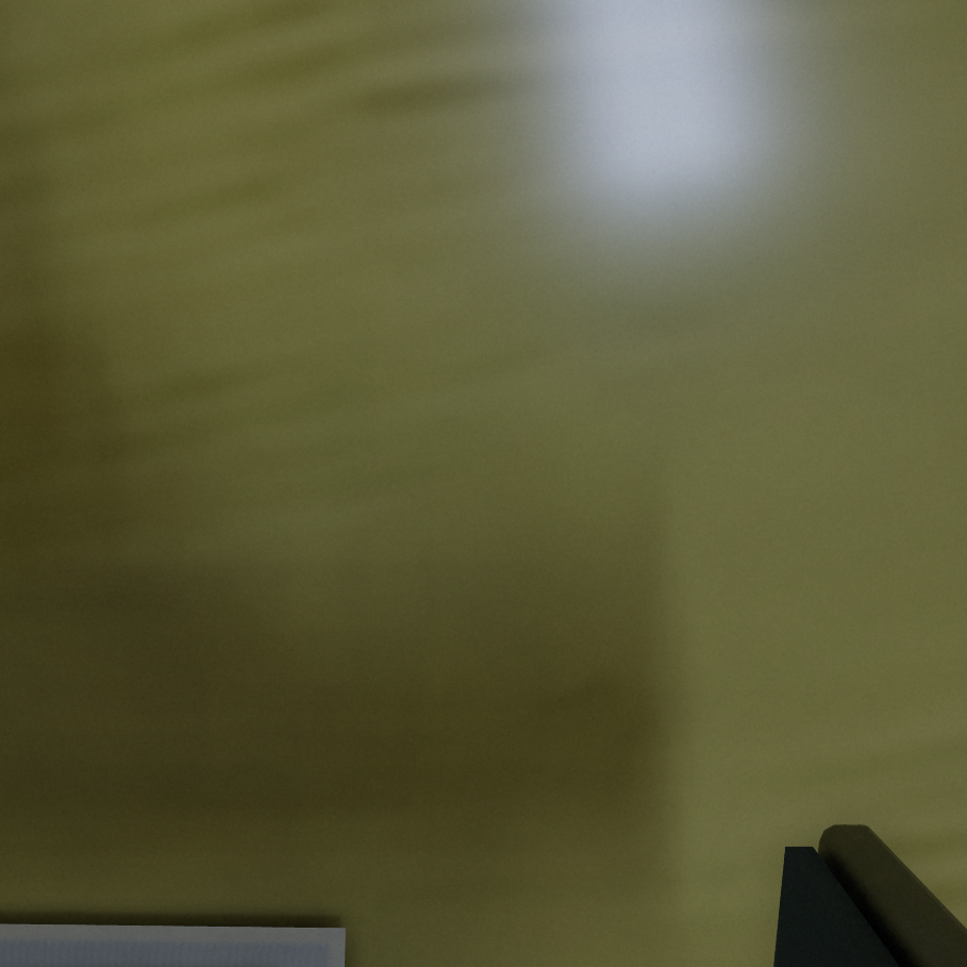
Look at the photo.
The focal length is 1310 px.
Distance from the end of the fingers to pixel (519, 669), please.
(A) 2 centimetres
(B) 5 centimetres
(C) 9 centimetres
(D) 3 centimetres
(B) 5 centimetres
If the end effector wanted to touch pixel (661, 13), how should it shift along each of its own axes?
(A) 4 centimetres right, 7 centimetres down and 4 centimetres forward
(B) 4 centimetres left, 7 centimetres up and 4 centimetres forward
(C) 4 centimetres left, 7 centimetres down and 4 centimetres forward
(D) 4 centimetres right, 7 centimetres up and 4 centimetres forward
(D) 4 centimetres right, 7 centimetres up and 4 centimetres forward
